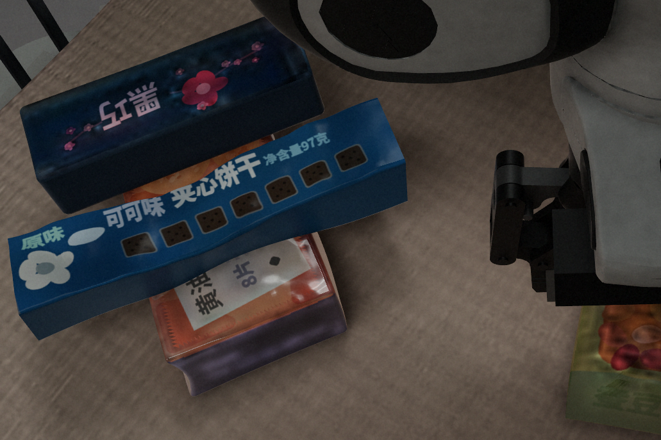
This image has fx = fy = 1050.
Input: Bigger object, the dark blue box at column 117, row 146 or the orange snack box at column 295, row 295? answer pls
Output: The dark blue box
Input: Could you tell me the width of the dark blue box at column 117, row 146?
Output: ~2.5 inches
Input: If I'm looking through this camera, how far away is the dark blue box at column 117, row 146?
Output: ~22.4 inches
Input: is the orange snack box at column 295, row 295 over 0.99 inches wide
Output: Yes
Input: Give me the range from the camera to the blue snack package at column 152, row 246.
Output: ~21.2 inches
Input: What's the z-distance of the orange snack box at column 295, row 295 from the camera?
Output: ~21.7 inches
